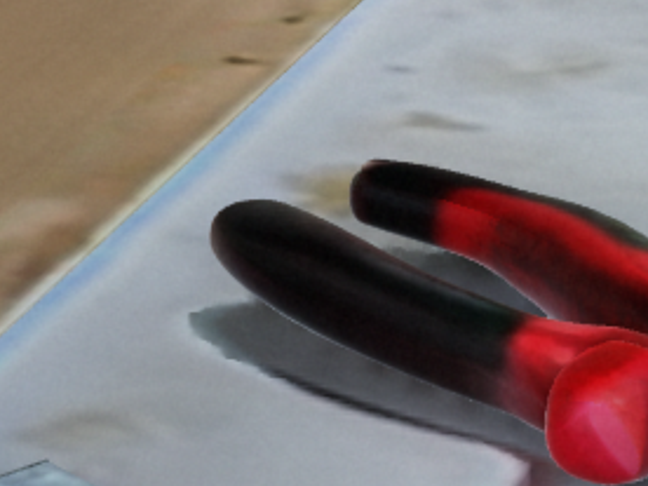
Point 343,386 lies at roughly 0.709 m from the camera.
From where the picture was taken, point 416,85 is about 0.848 m away.
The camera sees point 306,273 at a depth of 0.704 m.
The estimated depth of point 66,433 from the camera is 0.694 m.
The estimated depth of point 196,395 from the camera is 0.707 m.
